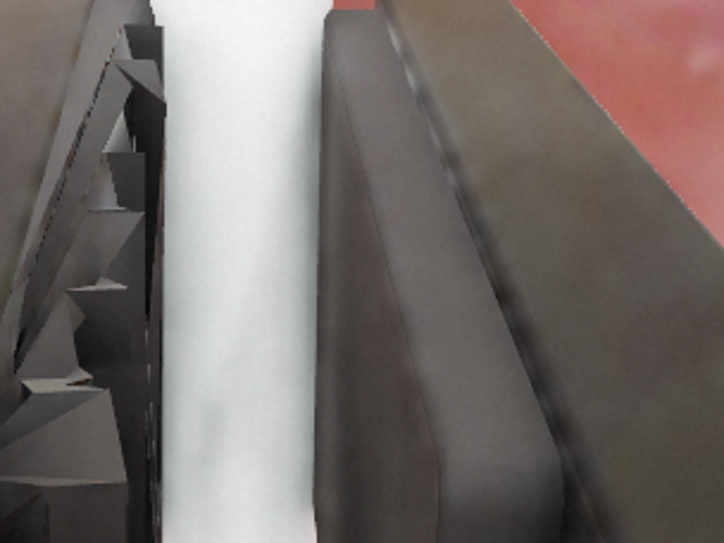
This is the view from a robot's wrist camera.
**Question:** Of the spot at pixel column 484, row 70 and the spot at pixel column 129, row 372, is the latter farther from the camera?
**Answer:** No.

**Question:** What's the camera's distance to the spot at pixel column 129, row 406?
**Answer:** Approximately 1.7 in.

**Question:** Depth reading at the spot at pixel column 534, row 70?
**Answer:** Approximately 2.5 in.

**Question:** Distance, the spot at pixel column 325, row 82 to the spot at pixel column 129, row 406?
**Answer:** Approximately 1.4 in.

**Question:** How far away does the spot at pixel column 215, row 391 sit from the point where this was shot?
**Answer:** Approximately 3.0 in.

